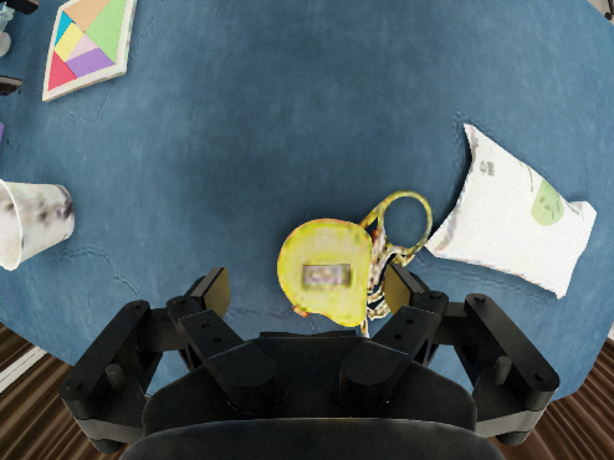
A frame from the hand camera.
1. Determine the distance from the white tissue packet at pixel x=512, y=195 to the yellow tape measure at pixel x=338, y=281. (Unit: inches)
6
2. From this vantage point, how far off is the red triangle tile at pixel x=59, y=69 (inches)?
7
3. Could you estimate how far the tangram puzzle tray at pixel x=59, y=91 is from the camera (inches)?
7
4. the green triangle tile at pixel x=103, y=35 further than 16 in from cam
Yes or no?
No.
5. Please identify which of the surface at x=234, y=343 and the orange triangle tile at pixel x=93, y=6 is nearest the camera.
surface at x=234, y=343
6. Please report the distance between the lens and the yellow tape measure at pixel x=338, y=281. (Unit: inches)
8
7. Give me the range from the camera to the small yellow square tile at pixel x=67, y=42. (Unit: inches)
7
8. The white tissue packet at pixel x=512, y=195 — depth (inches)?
7
